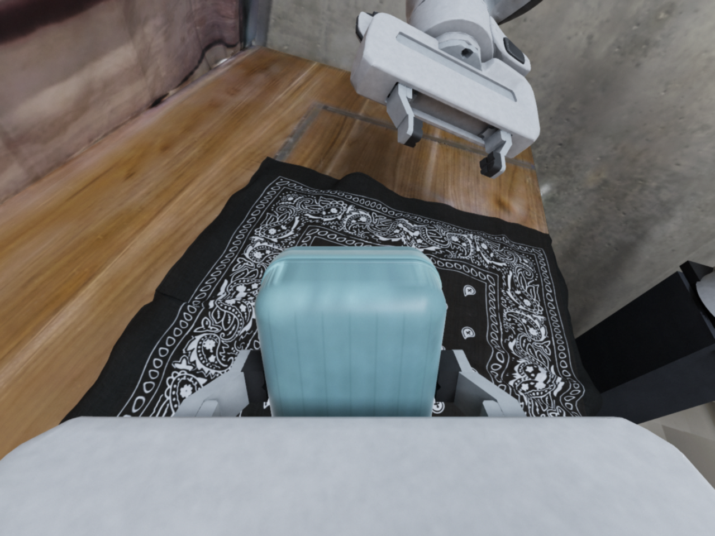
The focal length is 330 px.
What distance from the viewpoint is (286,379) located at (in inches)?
4.94

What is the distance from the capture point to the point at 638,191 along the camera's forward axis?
0.886m

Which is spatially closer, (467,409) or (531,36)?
(467,409)

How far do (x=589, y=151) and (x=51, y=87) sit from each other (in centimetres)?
108.6

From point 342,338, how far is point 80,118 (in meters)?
0.579

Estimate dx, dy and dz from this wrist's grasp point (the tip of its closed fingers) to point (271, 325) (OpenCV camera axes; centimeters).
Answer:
(-2.8, -2.4, -4.5)

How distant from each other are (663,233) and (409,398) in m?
1.209

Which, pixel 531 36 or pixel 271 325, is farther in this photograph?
pixel 531 36

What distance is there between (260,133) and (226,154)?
0.299 ft

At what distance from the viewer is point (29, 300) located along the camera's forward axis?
336 millimetres

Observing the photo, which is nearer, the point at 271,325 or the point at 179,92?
the point at 271,325

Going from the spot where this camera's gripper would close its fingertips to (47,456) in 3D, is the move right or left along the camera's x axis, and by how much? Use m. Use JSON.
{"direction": "left", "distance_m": 0.086}

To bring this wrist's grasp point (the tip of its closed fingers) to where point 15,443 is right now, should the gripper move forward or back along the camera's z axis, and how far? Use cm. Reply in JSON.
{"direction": "forward", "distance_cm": 10.2}

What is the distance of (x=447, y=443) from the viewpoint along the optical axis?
98mm

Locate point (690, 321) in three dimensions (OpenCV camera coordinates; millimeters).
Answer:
(524, 85, 513)

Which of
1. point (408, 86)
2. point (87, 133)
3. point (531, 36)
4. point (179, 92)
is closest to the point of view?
point (408, 86)

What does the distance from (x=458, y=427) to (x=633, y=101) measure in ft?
3.225

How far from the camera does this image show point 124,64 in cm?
50.6

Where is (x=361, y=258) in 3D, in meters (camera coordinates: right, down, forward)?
(0.002, -0.004, 0.134)

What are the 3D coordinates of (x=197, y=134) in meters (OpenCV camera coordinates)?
(-0.278, -0.233, 0.566)

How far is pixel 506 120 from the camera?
0.316 meters

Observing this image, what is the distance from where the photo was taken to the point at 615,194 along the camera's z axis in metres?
0.907

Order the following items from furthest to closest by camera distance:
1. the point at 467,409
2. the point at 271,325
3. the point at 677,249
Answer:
1. the point at 677,249
2. the point at 467,409
3. the point at 271,325

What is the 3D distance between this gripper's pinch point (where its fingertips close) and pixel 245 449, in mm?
72

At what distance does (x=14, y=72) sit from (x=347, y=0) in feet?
2.169

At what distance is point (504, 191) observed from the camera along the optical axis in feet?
2.026

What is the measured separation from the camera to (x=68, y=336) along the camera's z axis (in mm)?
320
